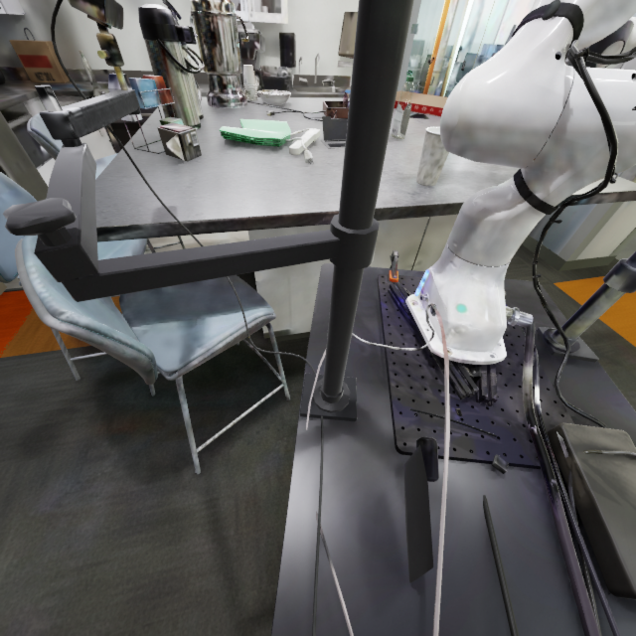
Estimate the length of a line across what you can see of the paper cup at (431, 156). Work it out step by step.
Actual size: about 7.4 cm
Edge pixels: (421, 154), (446, 159)
Apparent size = sqrt((446 - 421)^2 + (159 - 154)^2) = 25 px
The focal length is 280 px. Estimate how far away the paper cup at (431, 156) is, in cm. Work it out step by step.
Depth = focal length * actual size / apparent size = 280 * 7.4 / 25 = 82.9 cm
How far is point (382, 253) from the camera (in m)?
1.321
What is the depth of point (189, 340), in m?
0.889
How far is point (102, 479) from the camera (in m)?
1.142
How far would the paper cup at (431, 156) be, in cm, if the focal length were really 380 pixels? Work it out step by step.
Depth = focal length * actual size / apparent size = 380 * 7.4 / 25 = 112.5 cm
